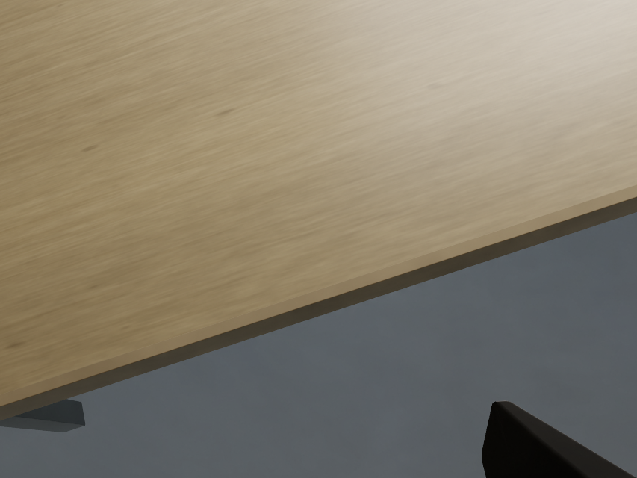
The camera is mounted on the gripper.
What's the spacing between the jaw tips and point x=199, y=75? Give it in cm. ~24.0 cm
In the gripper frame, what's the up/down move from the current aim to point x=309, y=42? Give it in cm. 3.0 cm up
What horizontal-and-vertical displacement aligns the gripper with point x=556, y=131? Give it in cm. 13.8 cm right, then 0.0 cm up
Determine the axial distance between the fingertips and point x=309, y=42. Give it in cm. ~24.0 cm
